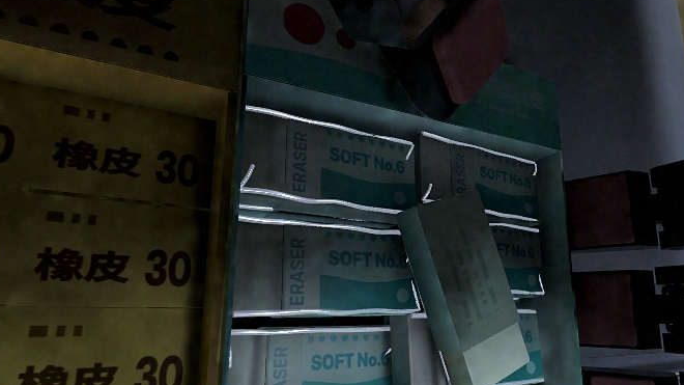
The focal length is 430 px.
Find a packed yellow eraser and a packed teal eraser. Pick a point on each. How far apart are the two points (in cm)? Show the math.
Packed yellow eraser: at (137, 352), depth ~ 9.6 cm
Packed teal eraser: at (296, 273), depth ~ 10.6 cm
Gap in the image plane ~ 3.8 cm
Depth gap = 10.6 - 9.6 = 1.0 cm
Straight-line distance = sqrt(gap in the image plane**2 + depth gap**2) = sqrt(3.8**2 + 1.0**2) = 3.9 cm
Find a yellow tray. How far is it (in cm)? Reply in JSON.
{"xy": [62, 7], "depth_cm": 8.8}
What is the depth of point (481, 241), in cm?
12.4
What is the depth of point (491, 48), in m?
0.105
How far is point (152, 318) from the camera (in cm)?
9.9
